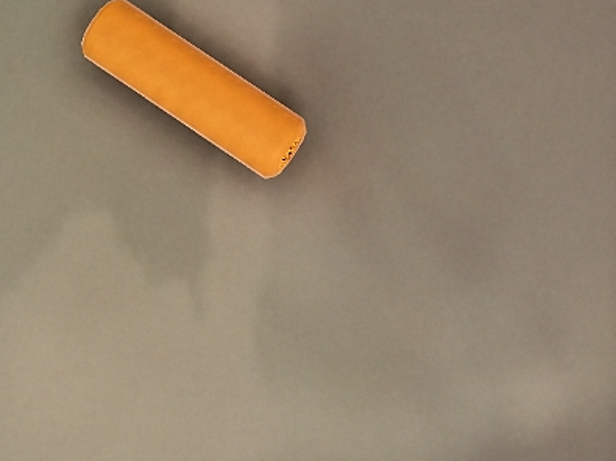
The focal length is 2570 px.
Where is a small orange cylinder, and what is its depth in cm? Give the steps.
Position in the image: (239, 111)
Opposite edges: (92, 20), (294, 155)
Size in pixels = √((294 − 92)² + (155 − 20)²) = 243 px
Real size ≈ 4.4 cm
Depth = focal length × real size ÷ size in pixels = 2570 × 4.4 ÷ 243 = 46.5 cm
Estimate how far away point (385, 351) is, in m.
0.460
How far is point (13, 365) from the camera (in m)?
0.466
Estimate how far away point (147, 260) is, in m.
0.469
